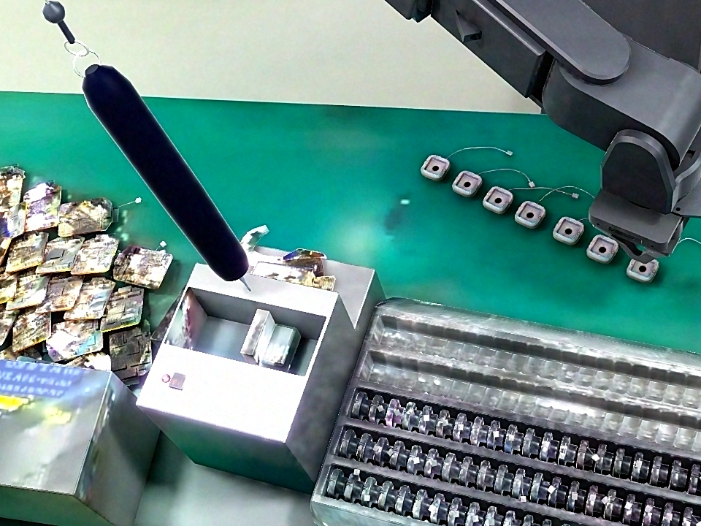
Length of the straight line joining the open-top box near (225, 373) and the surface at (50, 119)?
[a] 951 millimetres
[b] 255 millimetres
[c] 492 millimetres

[c]

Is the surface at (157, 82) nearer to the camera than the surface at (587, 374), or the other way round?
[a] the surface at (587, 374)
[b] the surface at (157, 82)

[a]

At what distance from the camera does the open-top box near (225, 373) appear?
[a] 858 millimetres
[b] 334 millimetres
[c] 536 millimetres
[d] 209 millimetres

[a]

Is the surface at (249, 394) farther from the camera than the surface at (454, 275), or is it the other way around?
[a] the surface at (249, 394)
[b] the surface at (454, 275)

[b]

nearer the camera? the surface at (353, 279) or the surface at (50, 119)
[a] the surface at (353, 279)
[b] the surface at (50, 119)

[a]

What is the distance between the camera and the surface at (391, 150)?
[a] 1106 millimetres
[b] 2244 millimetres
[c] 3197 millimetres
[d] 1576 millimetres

[a]

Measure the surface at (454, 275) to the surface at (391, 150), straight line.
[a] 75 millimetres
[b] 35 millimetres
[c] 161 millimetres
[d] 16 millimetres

[c]

